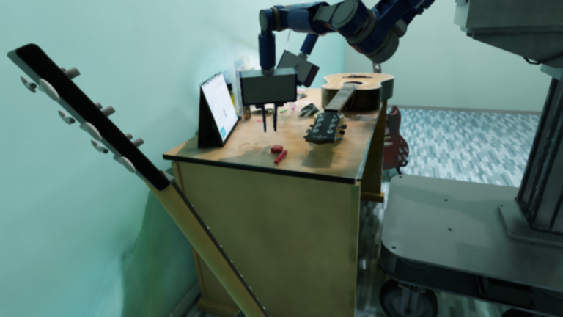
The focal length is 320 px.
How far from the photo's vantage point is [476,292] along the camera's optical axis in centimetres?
84.3

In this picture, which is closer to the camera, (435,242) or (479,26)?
(479,26)

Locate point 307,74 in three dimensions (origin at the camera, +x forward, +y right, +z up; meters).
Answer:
(1.172, 0.097, 0.312)

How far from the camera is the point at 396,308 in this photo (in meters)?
1.043

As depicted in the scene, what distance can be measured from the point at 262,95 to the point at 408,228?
602 millimetres

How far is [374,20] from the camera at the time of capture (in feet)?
1.772

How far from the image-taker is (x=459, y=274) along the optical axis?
902mm

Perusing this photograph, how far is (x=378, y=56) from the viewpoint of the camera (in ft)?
1.915

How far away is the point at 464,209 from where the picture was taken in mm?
1050

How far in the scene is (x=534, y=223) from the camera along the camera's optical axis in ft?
2.890

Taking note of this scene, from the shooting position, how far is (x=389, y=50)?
0.577 meters

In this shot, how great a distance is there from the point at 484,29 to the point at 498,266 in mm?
591

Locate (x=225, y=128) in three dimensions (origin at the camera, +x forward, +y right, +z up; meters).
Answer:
(1.017, -0.181, 0.098)

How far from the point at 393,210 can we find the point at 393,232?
123mm

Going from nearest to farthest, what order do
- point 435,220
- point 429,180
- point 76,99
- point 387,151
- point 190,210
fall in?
point 76,99
point 190,210
point 435,220
point 429,180
point 387,151

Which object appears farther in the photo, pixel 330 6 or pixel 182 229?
pixel 330 6

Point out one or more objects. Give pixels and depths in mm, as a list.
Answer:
- desk calendar (218, 116): 981 mm
- acoustic guitar (369, 85): 1261 mm
- grey crumpled cloth (308, 109): 1227 mm

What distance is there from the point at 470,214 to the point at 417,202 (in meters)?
0.160
